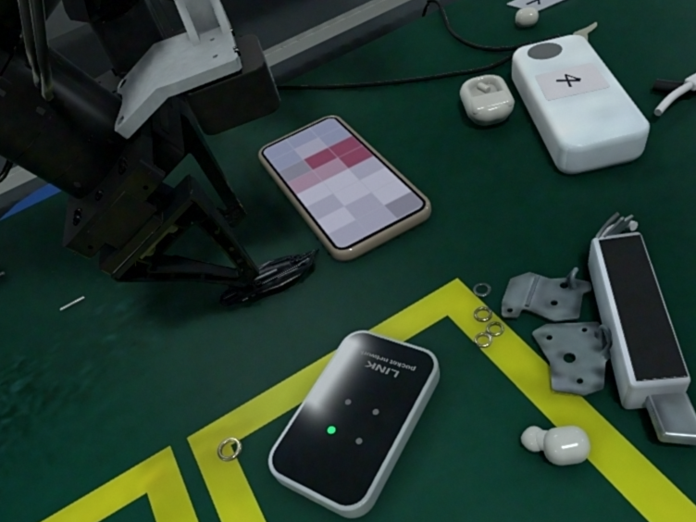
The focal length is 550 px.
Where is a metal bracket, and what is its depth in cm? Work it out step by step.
Location: (522, 294)
Opposite edges: (502, 301), (585, 292)
Size in the image = sqrt((585 - 502)**2 + (301 - 292)**2) = 83 px
Actual size ~ 4.8 cm
Distance from the camera = focal length * actual size / size in the image = 550 * 4.8 / 83 = 31.8 cm
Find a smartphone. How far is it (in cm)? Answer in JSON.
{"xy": [356, 185], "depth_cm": 41.8}
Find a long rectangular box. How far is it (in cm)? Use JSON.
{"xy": [628, 306], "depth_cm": 28.7}
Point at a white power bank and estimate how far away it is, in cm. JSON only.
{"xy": [596, 118], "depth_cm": 38.2}
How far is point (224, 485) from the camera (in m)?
0.298
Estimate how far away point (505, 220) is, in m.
0.377
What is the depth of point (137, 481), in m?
0.311
